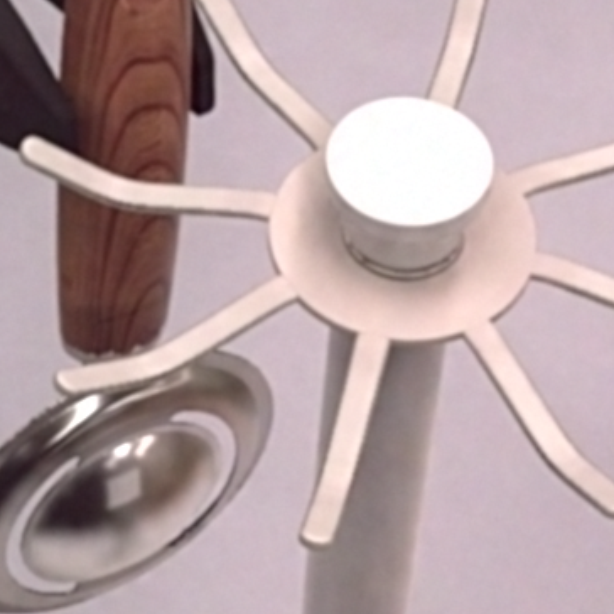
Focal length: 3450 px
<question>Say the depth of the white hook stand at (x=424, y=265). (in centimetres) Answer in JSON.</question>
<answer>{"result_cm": 50.9}</answer>
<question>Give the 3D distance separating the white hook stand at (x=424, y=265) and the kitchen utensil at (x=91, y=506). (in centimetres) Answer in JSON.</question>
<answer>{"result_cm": 16.7}</answer>
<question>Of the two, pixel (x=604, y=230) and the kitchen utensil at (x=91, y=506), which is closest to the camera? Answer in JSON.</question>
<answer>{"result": "kitchen utensil at (x=91, y=506)"}</answer>
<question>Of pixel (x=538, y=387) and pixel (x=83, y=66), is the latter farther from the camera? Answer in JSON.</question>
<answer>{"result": false}</answer>
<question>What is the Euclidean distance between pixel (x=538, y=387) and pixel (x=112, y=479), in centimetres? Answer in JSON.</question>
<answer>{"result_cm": 37.6}</answer>
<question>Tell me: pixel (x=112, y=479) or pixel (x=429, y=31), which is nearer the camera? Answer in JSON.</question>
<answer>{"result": "pixel (x=112, y=479)"}</answer>
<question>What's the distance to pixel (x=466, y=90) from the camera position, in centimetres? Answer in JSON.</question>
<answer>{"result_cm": 109.0}</answer>
